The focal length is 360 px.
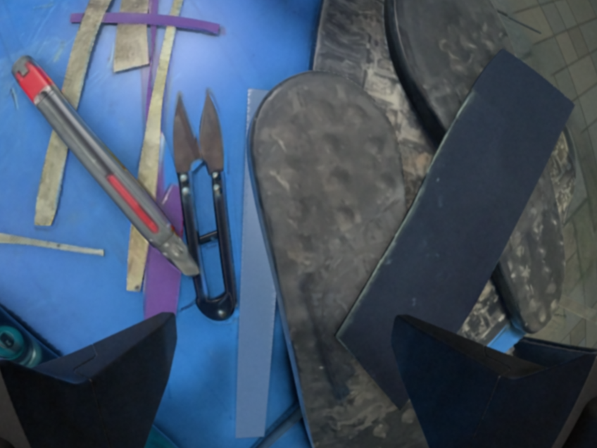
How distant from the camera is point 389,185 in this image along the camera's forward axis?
0.566 ft

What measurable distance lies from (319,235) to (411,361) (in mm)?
82

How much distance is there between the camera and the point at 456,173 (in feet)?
0.583

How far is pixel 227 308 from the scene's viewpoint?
0.181 m

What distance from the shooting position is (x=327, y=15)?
174 mm

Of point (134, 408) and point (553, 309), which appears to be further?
point (553, 309)

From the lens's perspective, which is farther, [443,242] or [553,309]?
[553,309]

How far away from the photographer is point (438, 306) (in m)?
0.185

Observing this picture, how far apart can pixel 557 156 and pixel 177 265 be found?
273 mm

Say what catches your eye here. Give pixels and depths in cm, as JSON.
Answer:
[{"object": "narrow beige strip", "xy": [151, 179], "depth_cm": 16.7}, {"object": "black thread snips", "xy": [188, 160], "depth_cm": 17.0}, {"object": "thin purple strip", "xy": [179, 20], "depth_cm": 15.9}, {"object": "dark rectangular sheet", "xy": [494, 163], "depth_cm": 18.3}, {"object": "dark grey shoe sole", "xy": [451, 48], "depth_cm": 17.3}]

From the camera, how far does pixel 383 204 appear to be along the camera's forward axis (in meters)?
0.173

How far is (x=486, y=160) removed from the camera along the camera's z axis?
0.597 ft

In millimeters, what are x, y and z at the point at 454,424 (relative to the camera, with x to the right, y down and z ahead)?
(40, 47, 73)

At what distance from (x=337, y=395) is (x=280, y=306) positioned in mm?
61

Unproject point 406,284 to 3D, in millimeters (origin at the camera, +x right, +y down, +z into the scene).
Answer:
(56, 30, 178)

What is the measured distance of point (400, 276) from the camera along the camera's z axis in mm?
177

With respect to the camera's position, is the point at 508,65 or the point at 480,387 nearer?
the point at 480,387

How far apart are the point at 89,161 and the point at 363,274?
144mm
